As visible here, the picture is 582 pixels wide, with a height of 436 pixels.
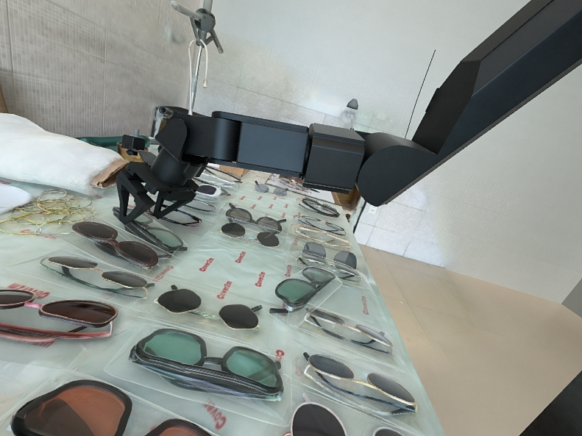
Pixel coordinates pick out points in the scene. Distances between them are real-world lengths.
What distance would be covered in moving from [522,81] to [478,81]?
4.9 cm

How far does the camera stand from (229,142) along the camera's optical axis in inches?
13.13

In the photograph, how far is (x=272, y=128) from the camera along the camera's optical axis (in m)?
0.327

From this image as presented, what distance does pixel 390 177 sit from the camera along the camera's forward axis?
1.104 ft

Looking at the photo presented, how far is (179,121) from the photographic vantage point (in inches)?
12.99

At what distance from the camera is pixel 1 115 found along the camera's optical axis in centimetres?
51.5

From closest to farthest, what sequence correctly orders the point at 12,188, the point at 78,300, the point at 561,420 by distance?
the point at 78,300
the point at 561,420
the point at 12,188

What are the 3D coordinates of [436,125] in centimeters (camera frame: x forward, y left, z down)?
(32.9, -21.8, -14.1)

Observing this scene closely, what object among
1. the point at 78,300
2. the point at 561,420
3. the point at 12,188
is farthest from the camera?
the point at 12,188

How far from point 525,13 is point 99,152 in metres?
0.750

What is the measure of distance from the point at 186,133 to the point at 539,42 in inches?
17.59

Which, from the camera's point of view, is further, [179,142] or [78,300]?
[179,142]

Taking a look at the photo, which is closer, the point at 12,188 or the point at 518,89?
the point at 518,89

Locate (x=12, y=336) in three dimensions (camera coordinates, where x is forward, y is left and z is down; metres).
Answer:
(0.227, 0.255, 0.106)

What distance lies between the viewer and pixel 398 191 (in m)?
0.349

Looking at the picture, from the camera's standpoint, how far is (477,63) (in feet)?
0.904

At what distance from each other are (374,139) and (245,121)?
7.90 inches

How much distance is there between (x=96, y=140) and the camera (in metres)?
0.686

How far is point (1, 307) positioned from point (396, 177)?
0.456 m

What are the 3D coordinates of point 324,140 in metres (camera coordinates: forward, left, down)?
(0.319, -0.050, -0.114)

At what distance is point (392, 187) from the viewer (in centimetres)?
34.5

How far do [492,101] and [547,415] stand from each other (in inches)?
15.83

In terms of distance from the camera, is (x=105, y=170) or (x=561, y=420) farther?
(x=105, y=170)
